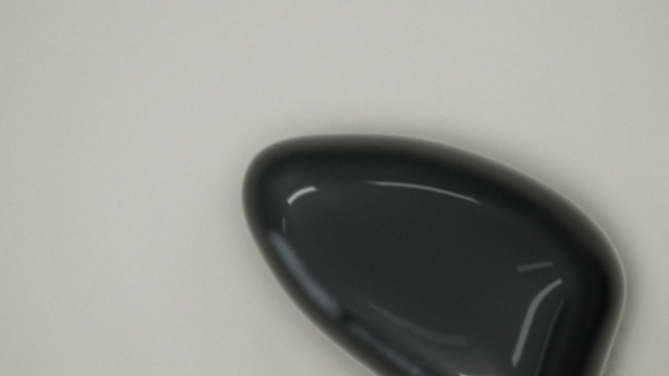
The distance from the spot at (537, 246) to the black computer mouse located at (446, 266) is 2.1 centimeters.
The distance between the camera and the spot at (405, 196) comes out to 40.2 centimeters.
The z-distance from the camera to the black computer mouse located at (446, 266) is 39.4 centimeters.
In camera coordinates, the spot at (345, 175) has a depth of 40.8 centimeters.
